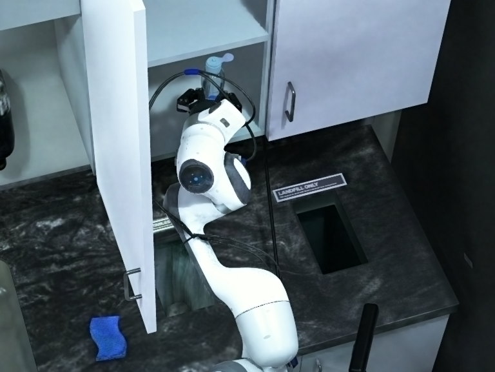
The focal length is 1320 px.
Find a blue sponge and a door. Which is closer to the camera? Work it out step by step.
Blue sponge: pixel (104, 332), depth: about 317.6 cm
Door: pixel (110, 121), depth: about 243.9 cm
Compare the depths: 243.9 < 317.6
Closer: door
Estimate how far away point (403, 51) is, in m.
2.88
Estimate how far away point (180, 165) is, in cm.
253.4
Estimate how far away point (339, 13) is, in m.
2.71
